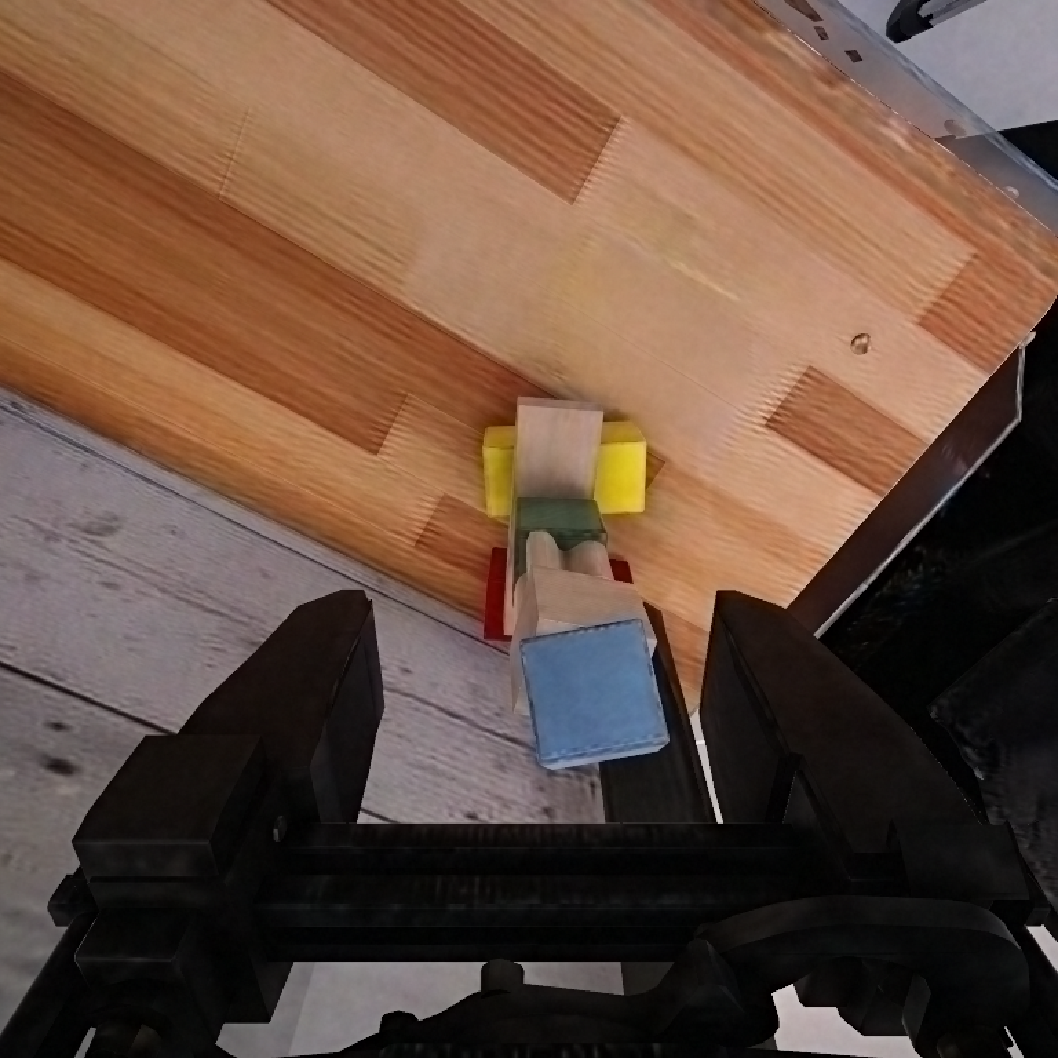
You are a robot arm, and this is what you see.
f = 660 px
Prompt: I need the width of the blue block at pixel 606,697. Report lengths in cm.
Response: 2.9 cm.

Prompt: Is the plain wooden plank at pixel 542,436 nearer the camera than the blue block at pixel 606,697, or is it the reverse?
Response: The blue block.

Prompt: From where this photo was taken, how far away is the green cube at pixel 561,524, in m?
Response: 0.207 m.

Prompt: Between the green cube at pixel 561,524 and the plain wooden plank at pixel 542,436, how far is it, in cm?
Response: 3.3 cm.

